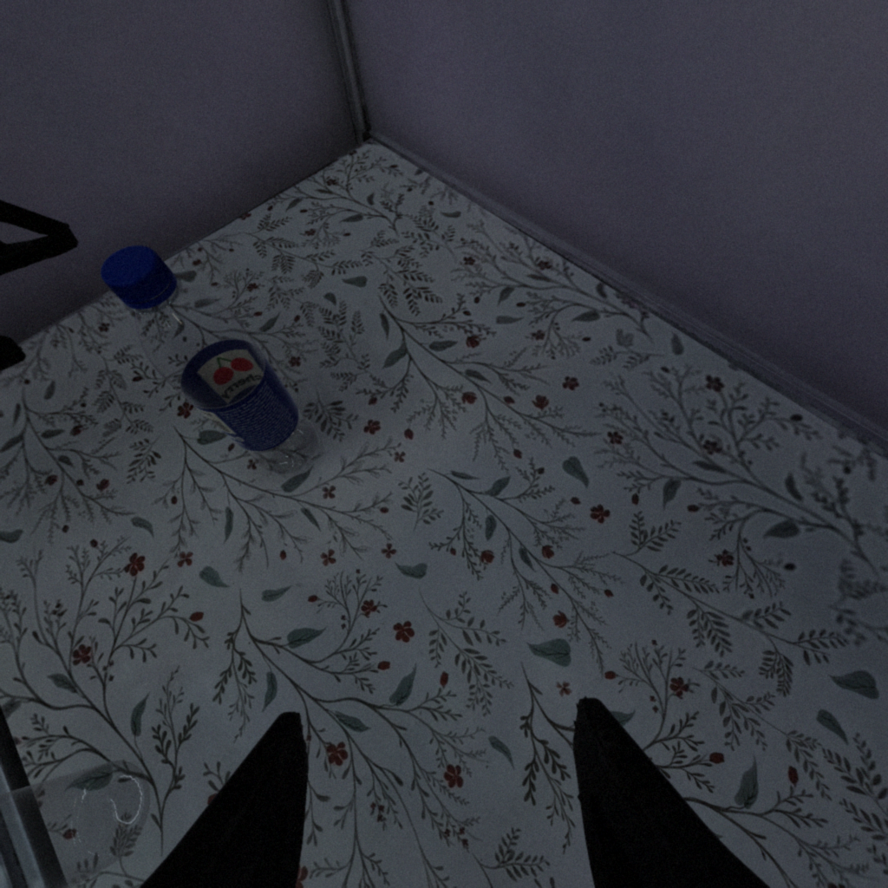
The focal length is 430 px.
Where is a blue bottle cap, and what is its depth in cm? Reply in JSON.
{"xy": [134, 278], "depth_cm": 22.0}
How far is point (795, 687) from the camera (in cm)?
32.7
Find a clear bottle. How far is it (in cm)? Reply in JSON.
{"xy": [227, 376], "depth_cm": 28.0}
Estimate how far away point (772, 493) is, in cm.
39.3
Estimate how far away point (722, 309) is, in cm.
46.2
